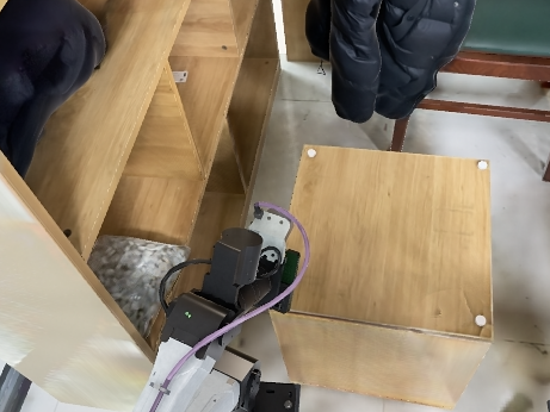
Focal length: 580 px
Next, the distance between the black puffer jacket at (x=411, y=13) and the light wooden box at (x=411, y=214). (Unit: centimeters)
Roughly 44.7 centimeters in a straight line.
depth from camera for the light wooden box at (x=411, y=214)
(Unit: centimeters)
The light wooden box at (x=411, y=214) sits about 112.1 centimeters away.
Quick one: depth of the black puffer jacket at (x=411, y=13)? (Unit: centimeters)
It's 123.7 centimeters away.
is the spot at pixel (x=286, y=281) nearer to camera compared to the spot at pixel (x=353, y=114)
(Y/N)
Y
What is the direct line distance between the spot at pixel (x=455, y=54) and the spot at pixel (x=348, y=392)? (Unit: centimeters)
The distance is about 82.9 centimeters.
